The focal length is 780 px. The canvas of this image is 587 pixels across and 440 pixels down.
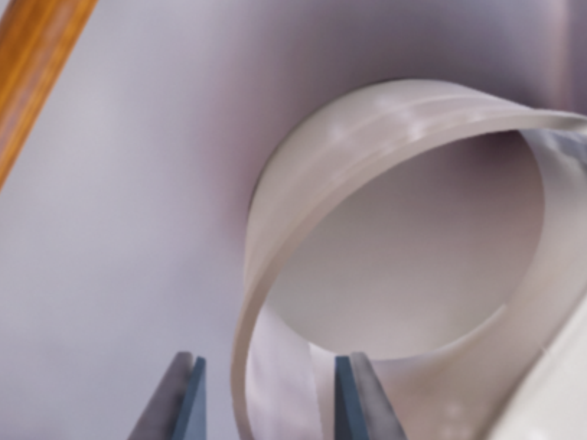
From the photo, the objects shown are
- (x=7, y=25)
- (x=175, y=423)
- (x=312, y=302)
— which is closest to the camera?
(x=175, y=423)

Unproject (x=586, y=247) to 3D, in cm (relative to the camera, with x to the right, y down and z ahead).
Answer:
(9.3, 0.9, 25.1)

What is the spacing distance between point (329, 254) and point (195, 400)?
11.7 centimetres

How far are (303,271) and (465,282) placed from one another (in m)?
0.058

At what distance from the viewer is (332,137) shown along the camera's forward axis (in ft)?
0.682

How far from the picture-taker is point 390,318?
27.7 centimetres

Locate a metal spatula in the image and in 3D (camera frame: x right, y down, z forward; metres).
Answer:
(48, 6), at (-0.063, -0.055, 0.198)

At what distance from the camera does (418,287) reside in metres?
0.273

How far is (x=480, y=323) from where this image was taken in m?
0.285

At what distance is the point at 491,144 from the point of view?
10.02 inches

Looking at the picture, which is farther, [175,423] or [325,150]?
[325,150]

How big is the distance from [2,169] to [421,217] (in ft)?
0.435

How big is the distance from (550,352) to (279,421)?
0.096m

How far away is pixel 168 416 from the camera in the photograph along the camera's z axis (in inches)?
5.45

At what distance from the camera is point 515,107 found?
19.4 centimetres

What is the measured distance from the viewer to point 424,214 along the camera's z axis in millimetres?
261

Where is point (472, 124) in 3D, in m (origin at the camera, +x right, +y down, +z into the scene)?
(0.039, -0.021, 0.168)

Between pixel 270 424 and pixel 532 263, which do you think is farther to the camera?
pixel 532 263
